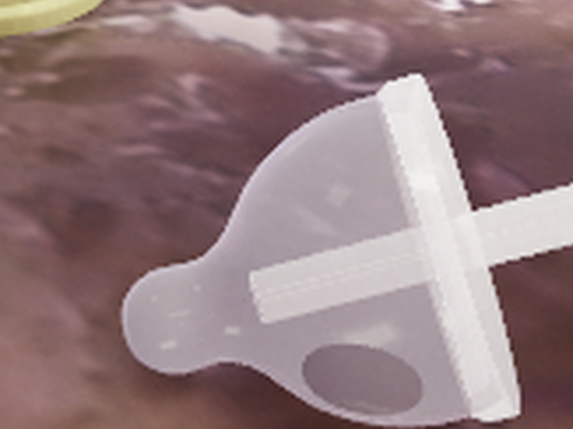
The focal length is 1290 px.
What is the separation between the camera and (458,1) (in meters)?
0.255

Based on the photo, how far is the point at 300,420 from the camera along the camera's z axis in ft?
0.472

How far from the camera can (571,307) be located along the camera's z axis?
0.172 meters

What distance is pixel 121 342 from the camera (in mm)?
150

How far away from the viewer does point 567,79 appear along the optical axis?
23.2 centimetres

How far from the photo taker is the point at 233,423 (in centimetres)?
14.1
